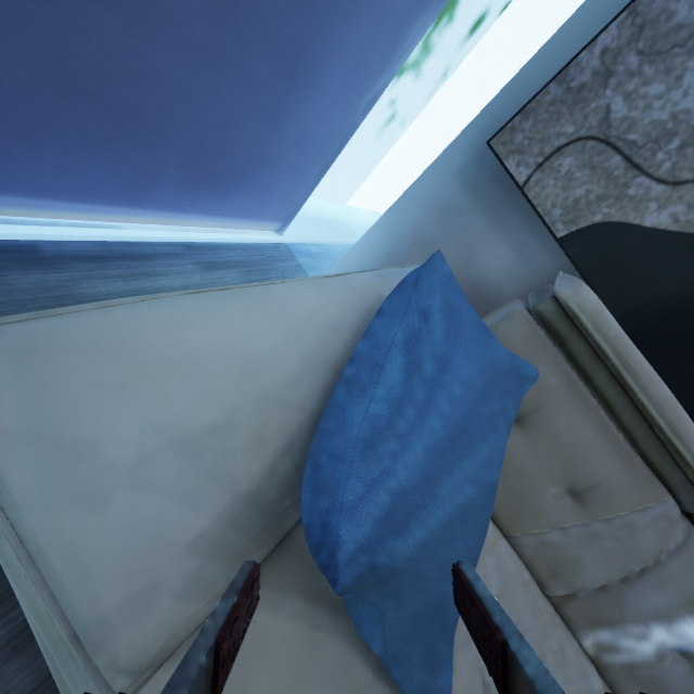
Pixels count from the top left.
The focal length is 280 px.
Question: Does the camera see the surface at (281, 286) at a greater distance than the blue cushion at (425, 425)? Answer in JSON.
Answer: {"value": true}

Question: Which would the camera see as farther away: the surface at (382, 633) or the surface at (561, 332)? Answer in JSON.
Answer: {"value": "surface at (561, 332)"}

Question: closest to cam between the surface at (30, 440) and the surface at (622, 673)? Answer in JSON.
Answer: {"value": "surface at (30, 440)"}

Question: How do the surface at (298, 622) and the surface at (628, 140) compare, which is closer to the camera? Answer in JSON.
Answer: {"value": "surface at (298, 622)"}

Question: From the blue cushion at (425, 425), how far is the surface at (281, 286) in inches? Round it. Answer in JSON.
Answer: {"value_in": 10}

